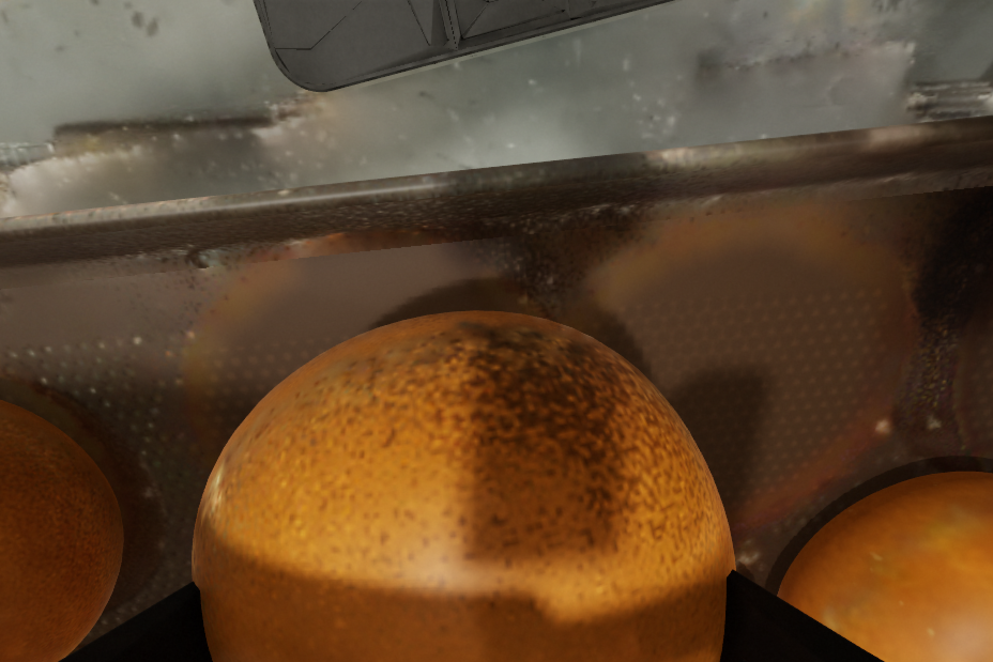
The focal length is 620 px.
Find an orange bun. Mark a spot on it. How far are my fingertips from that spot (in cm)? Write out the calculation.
Where the fingertips would meet: at (463, 599), depth ≈ 11.0 cm
Orange bun: at (443, 565), depth ≈ 8.0 cm
Forward = object depth - fingertip depth = 8.0 - 11.0 = -3.0 cm
Right of the fingertips ≈ -0.2 cm
Down from the fingertips ≈ -1.4 cm
Total distance = √(forward² + right² + down²) = √((-3.0)² + (-0.2)² + (-1.4)²) = 3.3 cm
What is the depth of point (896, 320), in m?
0.180
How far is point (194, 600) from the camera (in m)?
0.097
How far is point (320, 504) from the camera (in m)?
0.084
